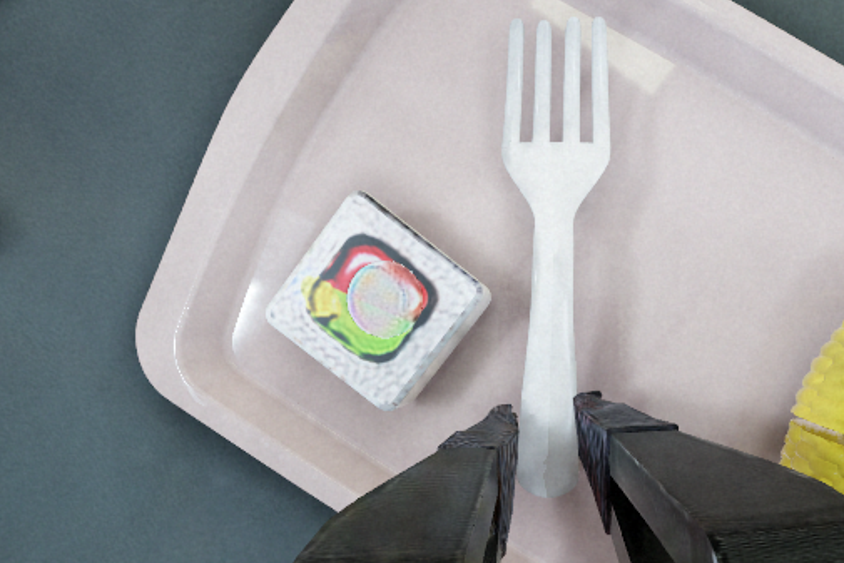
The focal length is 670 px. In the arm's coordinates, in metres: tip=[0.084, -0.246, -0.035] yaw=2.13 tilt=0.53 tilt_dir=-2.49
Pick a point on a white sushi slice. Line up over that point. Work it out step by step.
White sushi slice: pixel (393, 291)
Going straight down, the gripper lands at: (545, 404)
Error right in the image: about -0.032 m
Error up in the image: about 0.030 m
Image right, in the arm's axes = (cos(yaw), sin(yaw)) = (cos(2.13), sin(2.13)) = (-0.531, 0.848)
Image up, in the arm's axes = (-sin(yaw), cos(yaw)) = (-0.848, -0.531)
Move = error right * image right + error up * image up = -0.032 * (-0.531, 0.848) + 0.030 * (-0.848, -0.531) = (-0.008, -0.043) m
New position = tip + move = (0.084, -0.246) + (-0.008, -0.043) = (0.076, -0.289) m
Length of the move = sqrt((-0.008)^2 + (-0.043)^2) = 0.044 m
Lined up before moving (within 0.02 m)? 0.044 >= 0.02, so no
